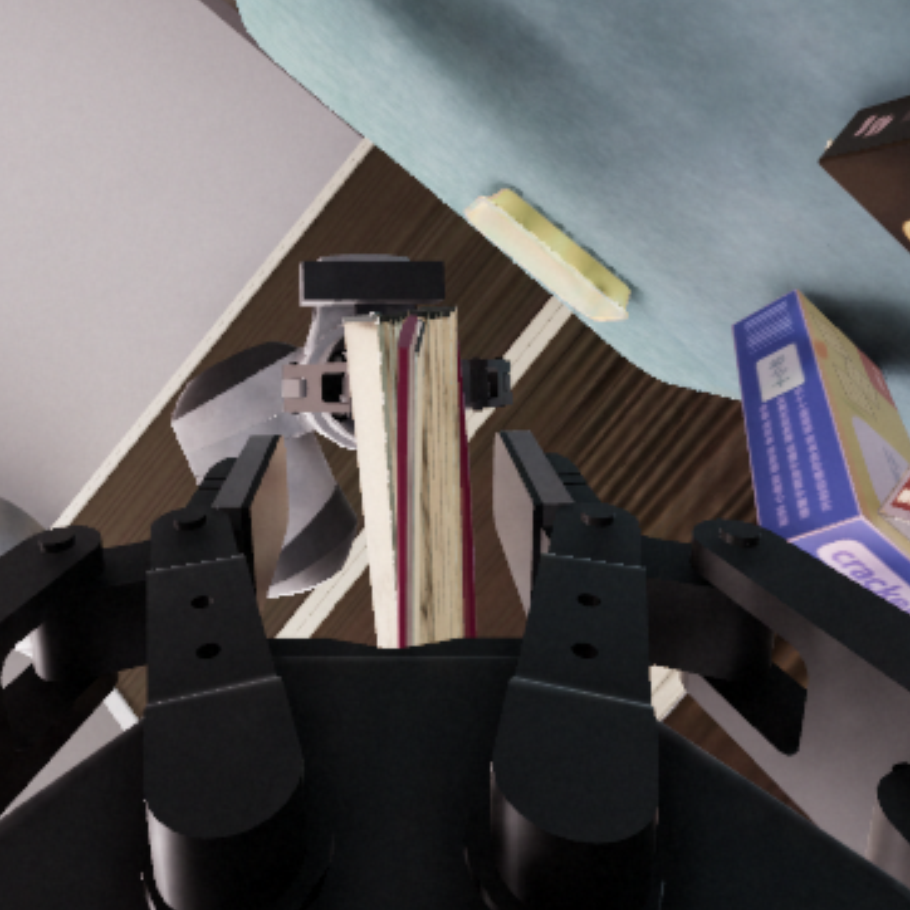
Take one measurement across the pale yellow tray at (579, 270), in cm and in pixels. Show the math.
Physical span ≈ 18.9 cm
Opposite edges: (480, 197), (628, 318)
Span in pixels = √((628 − 480)² + (318 − 197)²) = 191 px
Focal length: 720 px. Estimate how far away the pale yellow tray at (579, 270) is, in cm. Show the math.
Depth = focal length × physical span / span in pixels = 720 × 18.9 / 191 = 71.2 cm
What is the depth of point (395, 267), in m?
0.449
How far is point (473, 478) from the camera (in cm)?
116.4
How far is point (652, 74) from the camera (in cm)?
38.4
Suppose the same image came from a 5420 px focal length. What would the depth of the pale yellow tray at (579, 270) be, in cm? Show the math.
Depth = focal length × physical span / span in pixels = 5420 × 18.9 / 191 = 536.3 cm
